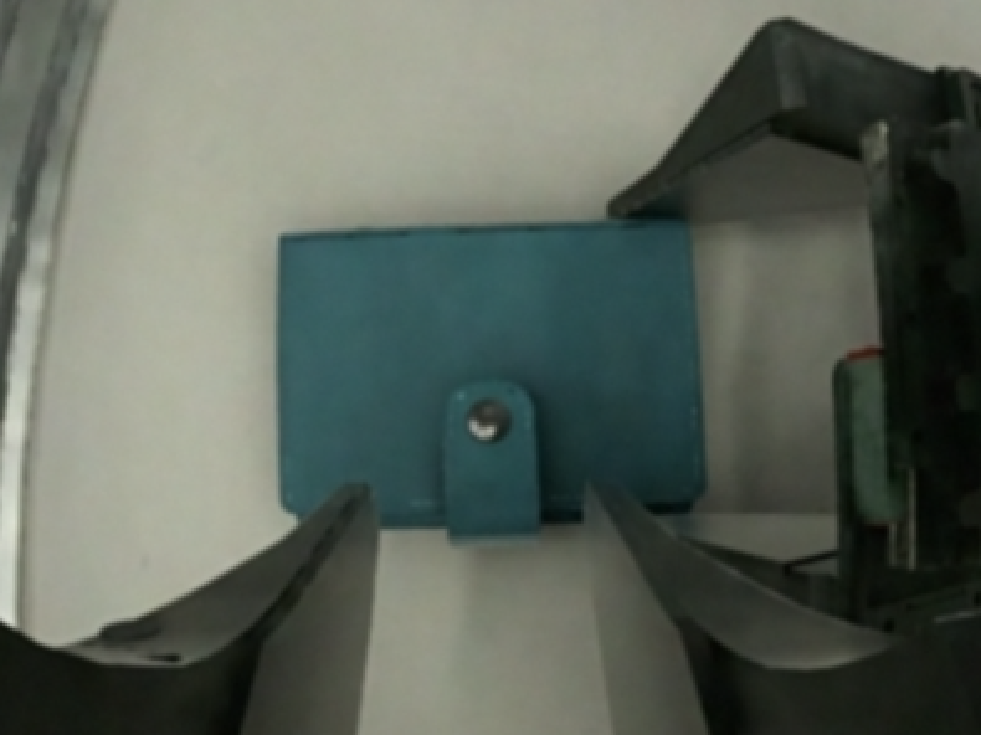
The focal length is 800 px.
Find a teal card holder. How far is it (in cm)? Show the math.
Location: (495, 324)
Endpoints: (275, 391), (702, 378)
Span in pixels = sqrt((702 - 275)^2 + (391 - 378)^2) = 427 px
Actual span: about 10.6 cm
Depth = focal length * actual span / span in pixels = 800 * 10.6 / 427 = 19.9 cm
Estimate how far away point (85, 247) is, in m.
0.22
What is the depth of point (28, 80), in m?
0.23
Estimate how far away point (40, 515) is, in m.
0.20
